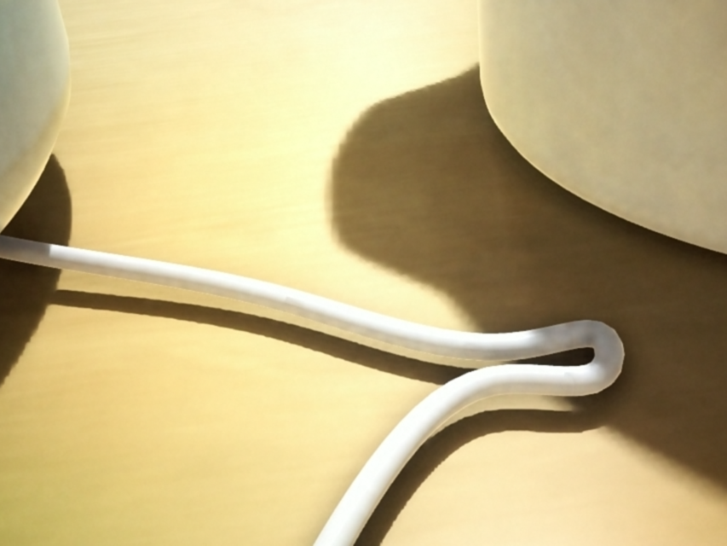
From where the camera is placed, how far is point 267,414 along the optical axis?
151 mm

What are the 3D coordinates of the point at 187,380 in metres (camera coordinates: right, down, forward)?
(-0.031, 0.019, 0.160)

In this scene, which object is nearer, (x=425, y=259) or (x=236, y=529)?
(x=236, y=529)

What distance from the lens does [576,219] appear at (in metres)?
0.192

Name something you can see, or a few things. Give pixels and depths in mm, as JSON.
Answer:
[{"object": "white cord", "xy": [429, 417], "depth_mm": 136}]

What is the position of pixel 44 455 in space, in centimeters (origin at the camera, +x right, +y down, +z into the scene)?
(-5.1, 2.9, 14.7)

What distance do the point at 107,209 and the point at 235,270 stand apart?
44 mm

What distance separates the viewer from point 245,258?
0.625ft

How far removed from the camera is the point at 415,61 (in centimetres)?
26.9

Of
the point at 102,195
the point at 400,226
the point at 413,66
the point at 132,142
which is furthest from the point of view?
the point at 413,66

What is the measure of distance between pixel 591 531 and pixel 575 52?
0.299ft

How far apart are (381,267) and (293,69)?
10.9 cm

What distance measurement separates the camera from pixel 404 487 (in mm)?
136

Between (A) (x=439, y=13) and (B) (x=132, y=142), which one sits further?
(A) (x=439, y=13)

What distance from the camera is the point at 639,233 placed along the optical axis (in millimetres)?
186

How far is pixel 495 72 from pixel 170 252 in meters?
0.083

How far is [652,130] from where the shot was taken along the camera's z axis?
0.168 meters

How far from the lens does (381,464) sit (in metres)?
0.129
